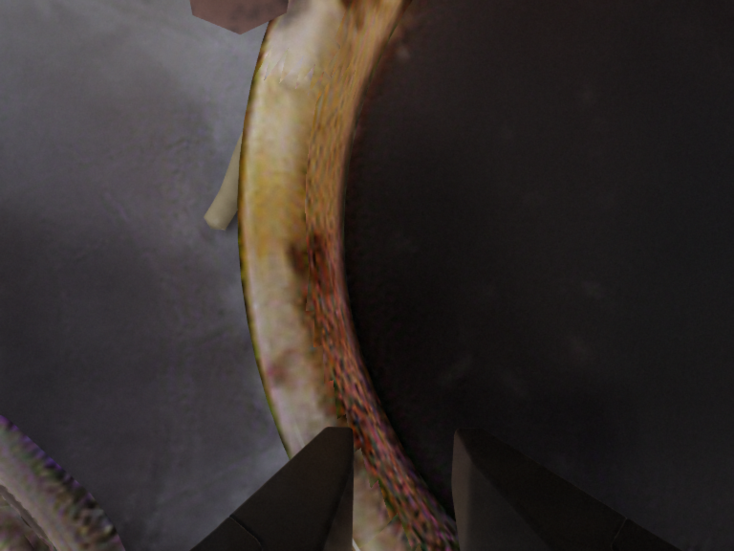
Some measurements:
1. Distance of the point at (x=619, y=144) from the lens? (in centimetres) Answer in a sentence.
Measured from the camera, the point at (x=619, y=144) is 16.1 centimetres away.
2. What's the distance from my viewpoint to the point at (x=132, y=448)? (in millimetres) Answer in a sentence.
The estimated depth of the point at (x=132, y=448) from the camera is 196 millimetres.
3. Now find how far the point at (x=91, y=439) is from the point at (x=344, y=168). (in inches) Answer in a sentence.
The point at (x=91, y=439) lies at a distance from the point at (x=344, y=168) of about 4.1 inches.
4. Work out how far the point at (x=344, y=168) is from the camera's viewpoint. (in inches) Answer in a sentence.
The estimated depth of the point at (x=344, y=168) from the camera is 6.3 inches.
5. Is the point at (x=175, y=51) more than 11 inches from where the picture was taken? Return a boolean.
False
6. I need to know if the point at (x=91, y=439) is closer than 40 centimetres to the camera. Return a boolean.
True
